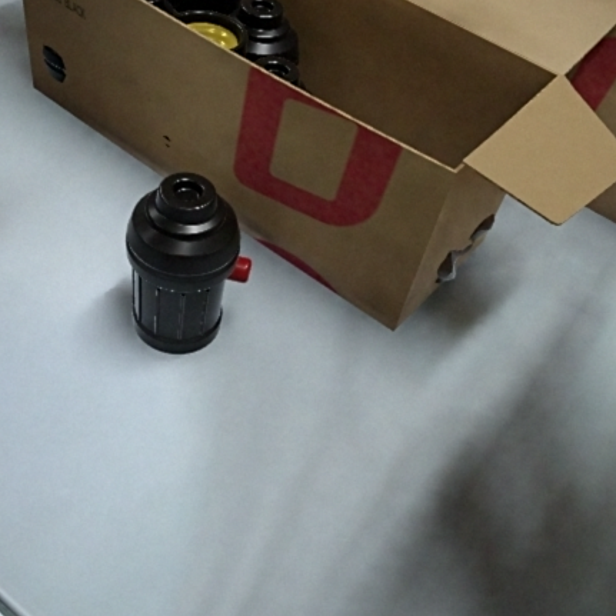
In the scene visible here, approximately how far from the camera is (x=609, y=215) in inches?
15.49

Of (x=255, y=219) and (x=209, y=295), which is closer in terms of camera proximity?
(x=209, y=295)

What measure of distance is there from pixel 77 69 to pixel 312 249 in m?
0.138

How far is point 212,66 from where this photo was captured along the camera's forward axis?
0.293 metres

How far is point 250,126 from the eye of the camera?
0.984 feet

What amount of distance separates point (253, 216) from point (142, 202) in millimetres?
76

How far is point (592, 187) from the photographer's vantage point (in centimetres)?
26.8

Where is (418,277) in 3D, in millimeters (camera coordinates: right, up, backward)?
(41, 12, -301)

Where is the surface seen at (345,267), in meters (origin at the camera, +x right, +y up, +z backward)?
(0.015, 0.016, -0.317)

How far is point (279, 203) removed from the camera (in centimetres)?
31.7

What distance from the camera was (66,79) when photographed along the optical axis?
36.2 cm

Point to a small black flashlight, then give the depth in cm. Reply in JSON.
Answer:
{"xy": [173, 229], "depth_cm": 25.3}

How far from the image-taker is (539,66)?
12.05 inches

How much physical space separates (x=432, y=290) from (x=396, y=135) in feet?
0.253

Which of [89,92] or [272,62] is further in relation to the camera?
[89,92]

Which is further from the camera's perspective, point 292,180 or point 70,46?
point 70,46

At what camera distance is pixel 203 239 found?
0.842ft

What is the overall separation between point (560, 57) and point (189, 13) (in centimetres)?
14.9
